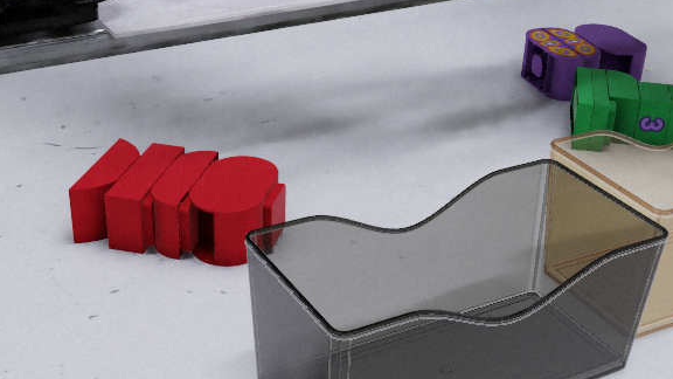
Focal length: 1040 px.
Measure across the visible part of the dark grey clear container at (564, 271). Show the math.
Physical span ≈ 17.1 cm
Opposite edges: (255, 362), (658, 264)
Apparent span = √((658 − 255)² + (362 − 264)²) = 415 px
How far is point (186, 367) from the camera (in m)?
0.454
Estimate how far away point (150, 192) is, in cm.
53.0
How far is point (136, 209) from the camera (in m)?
0.521
